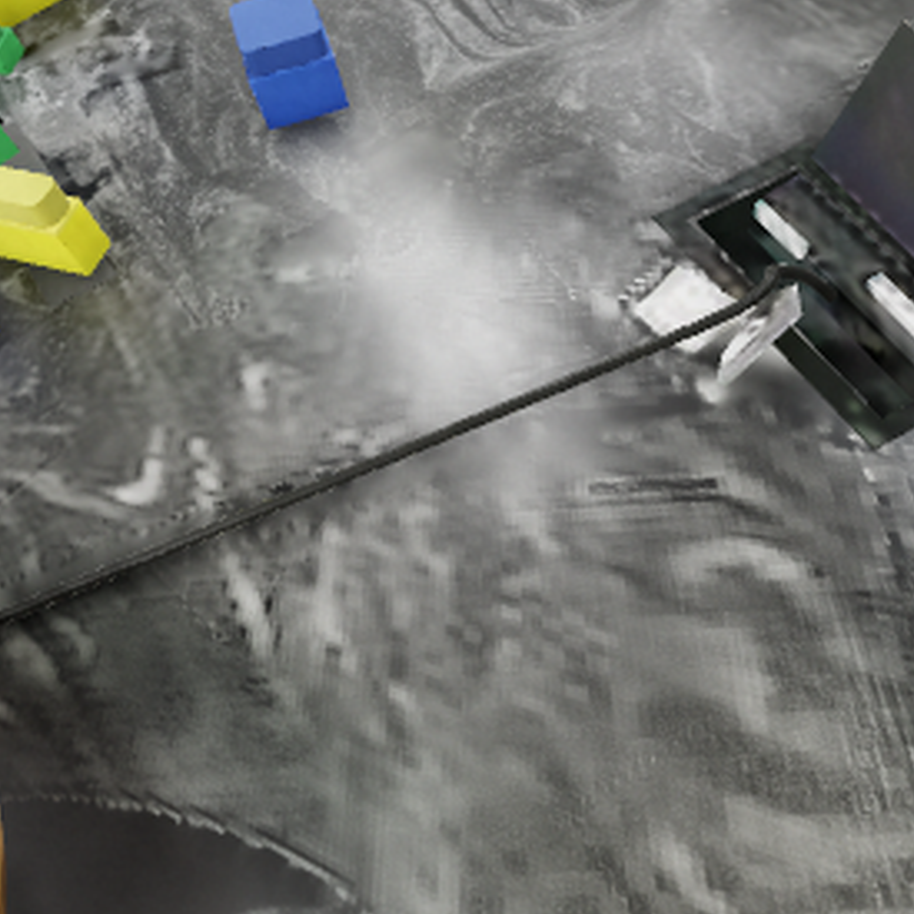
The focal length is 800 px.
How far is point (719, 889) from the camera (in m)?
0.368
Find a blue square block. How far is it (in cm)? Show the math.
Location: (280, 78)
Edge pixels: (246, 70), (328, 43)
Apparent size = sqrt((328 - 246)^2 + (70 - 43)^2) = 86 px
Actual size ≈ 6.1 cm
Distance = focal length * actual size / apparent size = 800 * 6.1 / 86 = 56.7 cm
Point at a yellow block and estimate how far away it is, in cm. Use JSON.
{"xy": [8, 214], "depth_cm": 51.8}
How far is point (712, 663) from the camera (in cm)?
41.1
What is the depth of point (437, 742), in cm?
40.4
